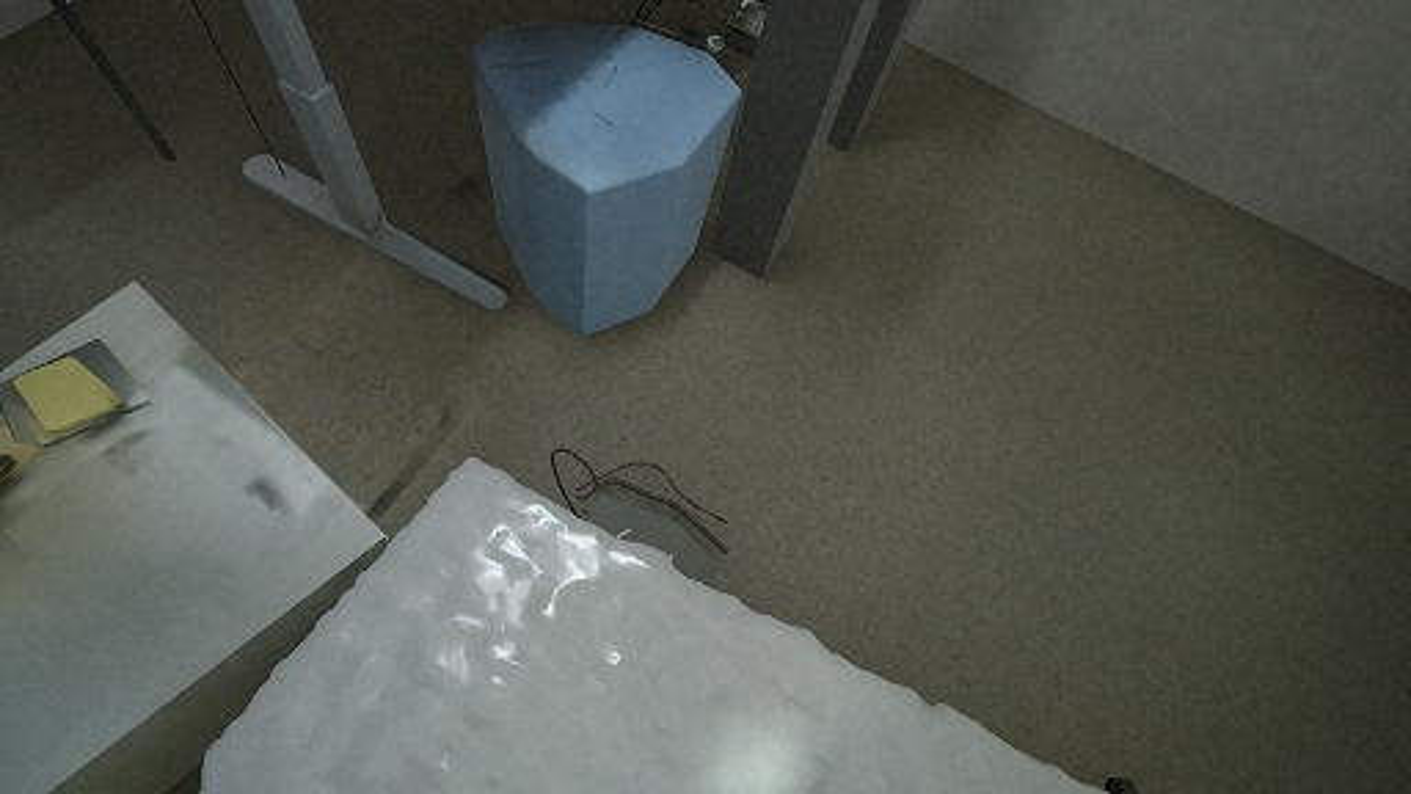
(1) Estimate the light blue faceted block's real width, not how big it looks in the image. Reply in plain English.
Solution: The estimated width of the light blue faceted block is 463 mm.
